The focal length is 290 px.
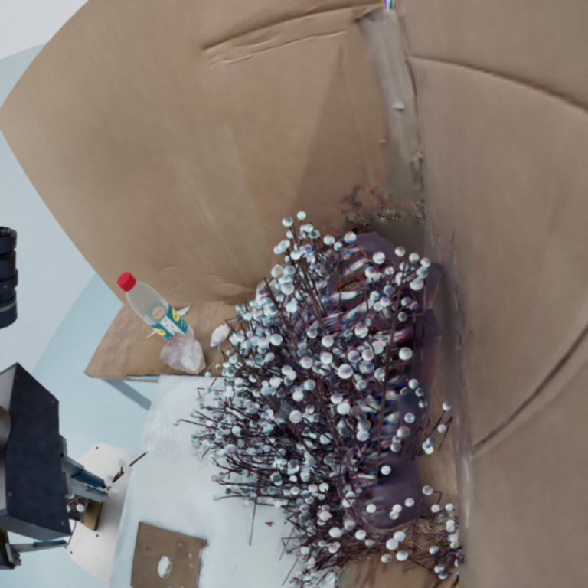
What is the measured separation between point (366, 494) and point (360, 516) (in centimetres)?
3.4

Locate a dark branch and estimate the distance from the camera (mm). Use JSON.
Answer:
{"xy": [113, 488], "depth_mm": 238}

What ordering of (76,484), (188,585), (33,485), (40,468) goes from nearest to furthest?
(33,485) < (40,468) < (76,484) < (188,585)

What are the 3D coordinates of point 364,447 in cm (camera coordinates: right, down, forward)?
(8.5, 18.5, 31.3)

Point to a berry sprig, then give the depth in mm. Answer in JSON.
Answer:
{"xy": [264, 389], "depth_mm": 329}

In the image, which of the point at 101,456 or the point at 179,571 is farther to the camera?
the point at 101,456

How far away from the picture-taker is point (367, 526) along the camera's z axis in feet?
0.935

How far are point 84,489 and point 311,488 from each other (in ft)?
0.850

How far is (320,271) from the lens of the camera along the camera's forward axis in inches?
14.92

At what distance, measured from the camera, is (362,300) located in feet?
1.192

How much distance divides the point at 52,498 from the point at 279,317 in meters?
0.320

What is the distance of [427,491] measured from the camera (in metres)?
0.273

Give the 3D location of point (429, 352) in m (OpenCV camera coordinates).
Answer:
(0.169, 0.073, 0.333)

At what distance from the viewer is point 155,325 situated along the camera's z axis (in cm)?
56.6

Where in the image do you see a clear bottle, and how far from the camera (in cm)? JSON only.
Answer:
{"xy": [149, 302], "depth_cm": 52.8}

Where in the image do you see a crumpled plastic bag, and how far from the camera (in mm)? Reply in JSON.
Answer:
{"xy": [191, 354], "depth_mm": 586}

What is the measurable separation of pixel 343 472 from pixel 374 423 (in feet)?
0.241

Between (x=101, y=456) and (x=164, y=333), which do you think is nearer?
(x=164, y=333)

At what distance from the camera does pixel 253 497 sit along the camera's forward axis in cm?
34.0

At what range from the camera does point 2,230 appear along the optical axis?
266 millimetres

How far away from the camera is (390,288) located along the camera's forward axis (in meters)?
0.310
